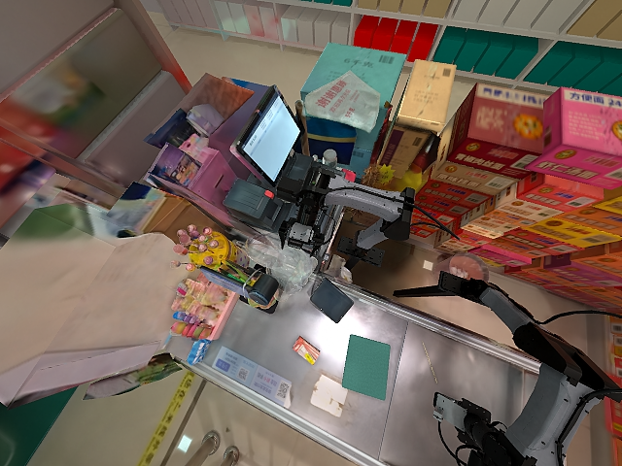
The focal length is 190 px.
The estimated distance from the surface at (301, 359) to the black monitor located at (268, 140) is 83.7 centimeters.
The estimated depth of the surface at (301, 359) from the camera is 74.2 centimeters.
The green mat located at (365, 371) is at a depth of 71.2 centimeters.
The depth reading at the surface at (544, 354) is 39.9 centimeters.
